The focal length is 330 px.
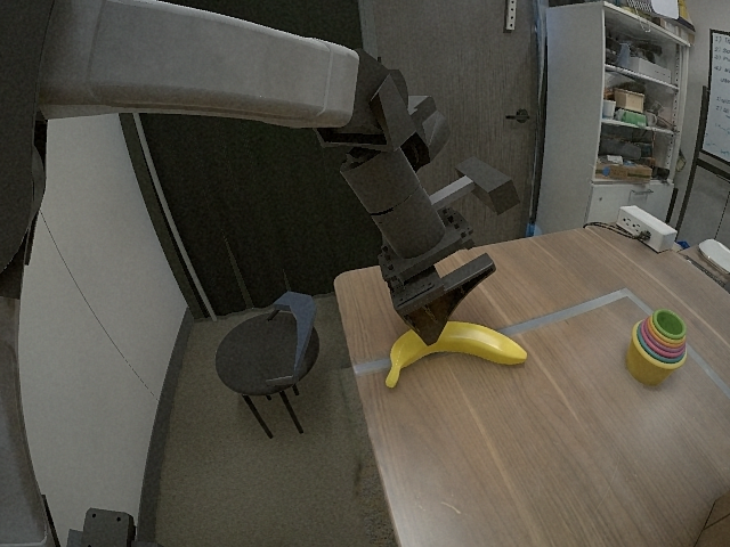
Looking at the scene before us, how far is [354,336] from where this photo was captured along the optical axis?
17.07 inches

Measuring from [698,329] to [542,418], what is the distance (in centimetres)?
34.9

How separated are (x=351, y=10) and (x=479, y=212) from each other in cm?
130.2

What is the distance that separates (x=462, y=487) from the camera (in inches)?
9.80

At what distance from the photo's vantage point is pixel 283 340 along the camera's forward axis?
3.548 feet

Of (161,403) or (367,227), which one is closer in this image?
(161,403)

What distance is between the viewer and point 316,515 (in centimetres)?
93.3

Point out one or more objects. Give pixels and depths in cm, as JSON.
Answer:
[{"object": "green stacking cup", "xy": [666, 325], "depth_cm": 28.4}, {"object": "square plate", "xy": [715, 250], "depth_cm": 73.9}, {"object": "white box", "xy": [650, 230], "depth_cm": 51.2}, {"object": "yellow banana", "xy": [470, 341], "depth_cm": 36.7}, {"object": "large yellow stacking cup", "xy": [639, 369], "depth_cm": 28.8}]

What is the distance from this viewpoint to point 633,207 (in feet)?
1.922

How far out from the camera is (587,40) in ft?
3.534

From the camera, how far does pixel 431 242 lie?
0.301 metres

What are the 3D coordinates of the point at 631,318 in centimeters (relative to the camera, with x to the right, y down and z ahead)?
(40.2, 6.8, 38.2)

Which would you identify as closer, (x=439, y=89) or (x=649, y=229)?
(x=649, y=229)

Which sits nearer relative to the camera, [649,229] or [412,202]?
[412,202]

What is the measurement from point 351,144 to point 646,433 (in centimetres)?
42.7

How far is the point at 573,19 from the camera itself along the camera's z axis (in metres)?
1.093

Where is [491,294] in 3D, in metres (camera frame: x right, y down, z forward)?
(0.191, 0.032, 0.474)

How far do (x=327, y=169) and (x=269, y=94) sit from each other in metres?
1.459
